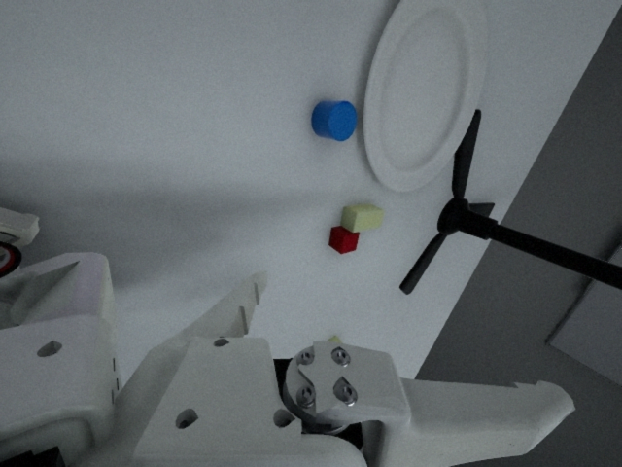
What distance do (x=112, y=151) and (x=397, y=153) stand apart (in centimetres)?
22.8

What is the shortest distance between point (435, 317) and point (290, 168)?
1.806 feet

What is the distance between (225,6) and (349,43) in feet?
0.279

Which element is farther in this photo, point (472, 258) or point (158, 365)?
point (472, 258)

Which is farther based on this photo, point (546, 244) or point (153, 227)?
point (546, 244)

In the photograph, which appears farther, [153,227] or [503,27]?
[503,27]

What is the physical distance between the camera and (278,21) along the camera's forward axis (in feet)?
0.454

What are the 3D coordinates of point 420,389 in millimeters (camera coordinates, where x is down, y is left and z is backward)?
(47, -33, -72)

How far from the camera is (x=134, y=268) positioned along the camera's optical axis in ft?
0.492

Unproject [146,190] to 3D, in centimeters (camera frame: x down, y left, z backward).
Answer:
(-2.5, 9.4, -13.6)

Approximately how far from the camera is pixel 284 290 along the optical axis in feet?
0.770

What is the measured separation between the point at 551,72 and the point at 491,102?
6.72 inches

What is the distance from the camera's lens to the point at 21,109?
0.100 metres

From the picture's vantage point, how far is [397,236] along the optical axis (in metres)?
0.312

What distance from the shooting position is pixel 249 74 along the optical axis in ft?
0.463

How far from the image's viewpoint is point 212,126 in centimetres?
14.2

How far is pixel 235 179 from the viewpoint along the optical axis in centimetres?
16.2
